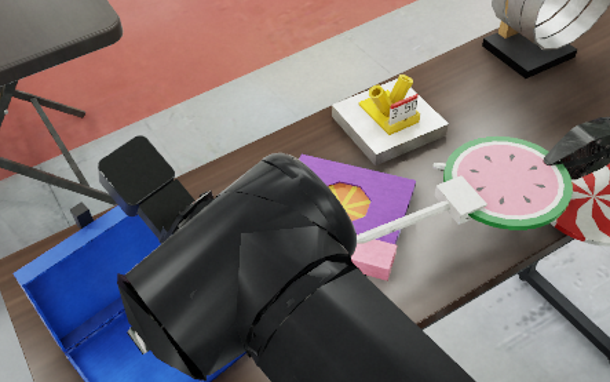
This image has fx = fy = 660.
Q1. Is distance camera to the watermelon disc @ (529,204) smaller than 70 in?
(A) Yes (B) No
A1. A

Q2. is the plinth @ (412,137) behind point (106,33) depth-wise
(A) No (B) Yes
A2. A

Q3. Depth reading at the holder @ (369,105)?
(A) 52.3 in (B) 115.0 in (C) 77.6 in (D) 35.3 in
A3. D

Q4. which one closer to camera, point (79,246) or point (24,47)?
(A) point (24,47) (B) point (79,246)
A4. B

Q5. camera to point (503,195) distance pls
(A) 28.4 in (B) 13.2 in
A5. A

